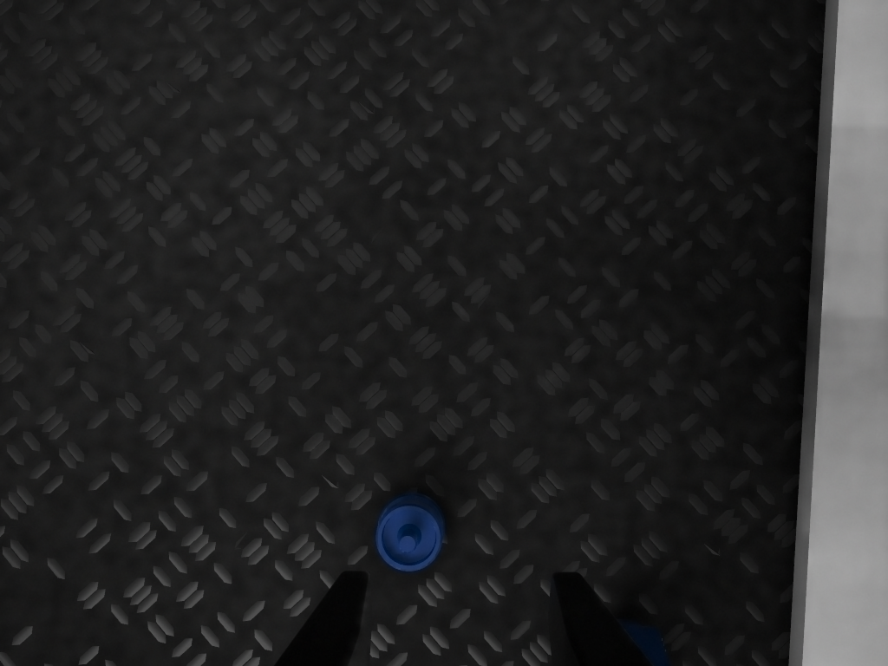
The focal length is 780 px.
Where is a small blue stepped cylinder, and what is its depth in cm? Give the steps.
Location: (418, 522)
Edge pixels: (378, 525), (443, 538)
Size in pixels = √((443 - 378)² + (538 - 525)²) = 66 px
Physical size ≈ 1.3 cm
Distance from the camera = focal length × physical size / size in pixels = 780 × 1.3 / 66 = 15.4 cm
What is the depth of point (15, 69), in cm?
18.1
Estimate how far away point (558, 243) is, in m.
0.179
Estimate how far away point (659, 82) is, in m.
0.183
